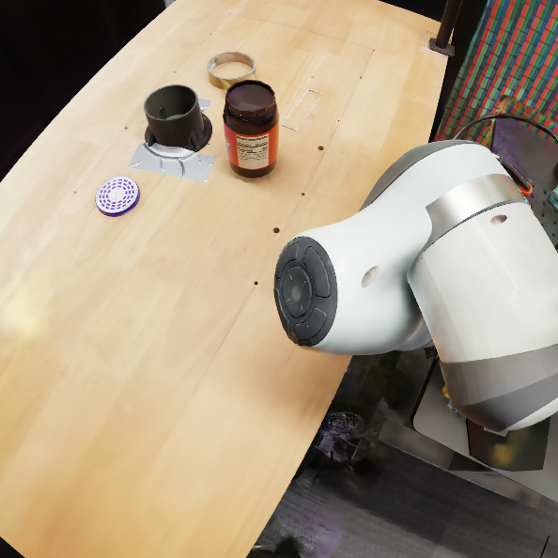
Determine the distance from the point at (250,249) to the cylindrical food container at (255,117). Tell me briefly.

The distance is about 6.4 inches.

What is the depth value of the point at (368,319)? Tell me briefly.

Roughly 9.7 inches.

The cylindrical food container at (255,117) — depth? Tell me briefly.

18.2 inches or so.

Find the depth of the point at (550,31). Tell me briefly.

33.1 inches, roughly.

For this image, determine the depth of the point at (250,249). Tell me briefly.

20.6 inches, roughly.

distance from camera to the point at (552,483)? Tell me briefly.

Around 17.3 inches.

